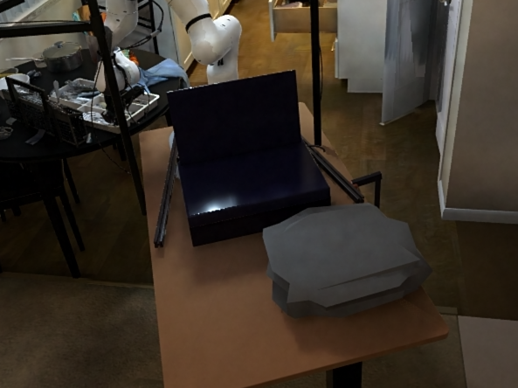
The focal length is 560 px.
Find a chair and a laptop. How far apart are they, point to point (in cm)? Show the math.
Chair: at (2, 188), depth ≈ 252.2 cm
Laptop: at (240, 174), depth ≈ 170.1 cm
Difference across the image ≈ 111.6 cm
Depth difference = 252.2 − 170.1 = 82.1 cm
Straight-line distance = √(difference across the image² + depth difference²) = √(111.6² + 82.1²) = 138.5 cm
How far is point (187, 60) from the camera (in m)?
4.22
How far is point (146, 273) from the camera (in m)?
2.64
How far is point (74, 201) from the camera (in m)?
3.15
